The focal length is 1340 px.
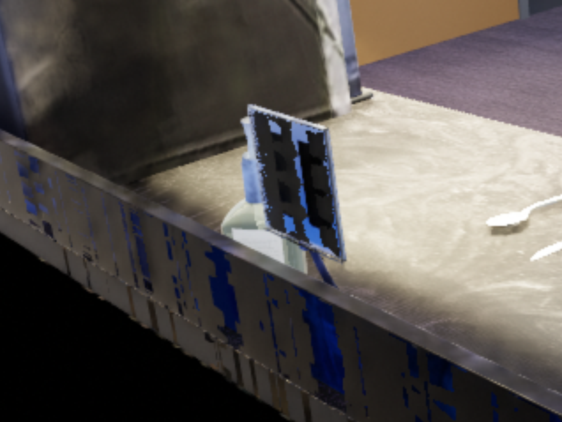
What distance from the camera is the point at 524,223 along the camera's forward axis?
1.441 metres

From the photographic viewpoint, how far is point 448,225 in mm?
1468

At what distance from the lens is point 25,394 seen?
1.932 m

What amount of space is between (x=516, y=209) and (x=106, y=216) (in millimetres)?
454

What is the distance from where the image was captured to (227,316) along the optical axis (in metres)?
1.291

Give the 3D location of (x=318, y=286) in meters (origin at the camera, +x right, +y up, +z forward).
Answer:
(0.031, -0.062, 1.095)

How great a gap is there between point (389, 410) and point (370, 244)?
0.431 meters

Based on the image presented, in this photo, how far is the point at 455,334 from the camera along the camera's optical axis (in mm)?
1212

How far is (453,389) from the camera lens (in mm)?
984

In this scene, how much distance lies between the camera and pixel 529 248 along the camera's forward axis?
137.5 centimetres

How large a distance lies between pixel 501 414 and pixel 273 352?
31.8 cm

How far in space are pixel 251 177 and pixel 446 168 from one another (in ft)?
1.572

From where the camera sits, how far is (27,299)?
1.776 metres

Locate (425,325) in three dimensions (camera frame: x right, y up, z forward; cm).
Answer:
(13.4, -10.7, 123.8)

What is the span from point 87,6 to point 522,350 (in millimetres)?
787

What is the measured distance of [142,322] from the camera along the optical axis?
1.434 meters

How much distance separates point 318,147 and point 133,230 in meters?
0.417

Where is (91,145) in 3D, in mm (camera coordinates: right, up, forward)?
(-243, 83, 1726)
